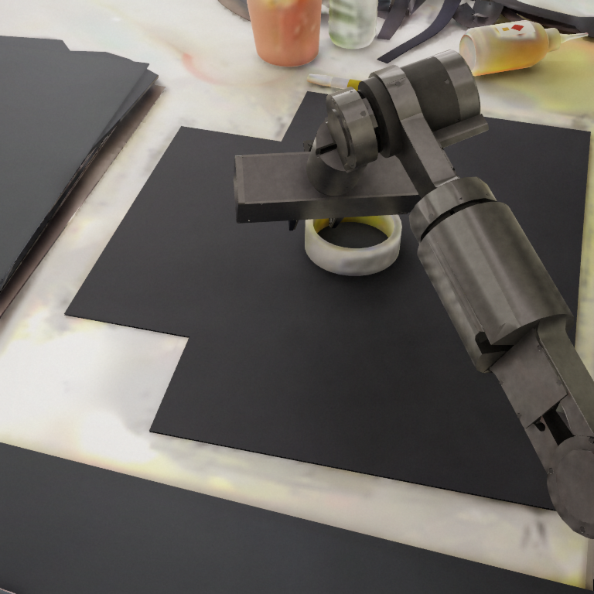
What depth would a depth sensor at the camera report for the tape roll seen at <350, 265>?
Roughly 1064 millimeters
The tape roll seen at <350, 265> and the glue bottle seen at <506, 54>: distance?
Roughly 469 millimeters
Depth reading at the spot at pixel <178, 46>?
Roughly 1447 millimeters
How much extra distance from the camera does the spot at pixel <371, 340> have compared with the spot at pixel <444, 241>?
Roughly 305 millimeters
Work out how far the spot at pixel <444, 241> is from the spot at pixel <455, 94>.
Roughly 125 millimeters
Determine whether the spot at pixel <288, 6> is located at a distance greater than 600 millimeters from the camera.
Yes
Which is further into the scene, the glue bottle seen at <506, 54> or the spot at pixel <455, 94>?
The glue bottle seen at <506, 54>
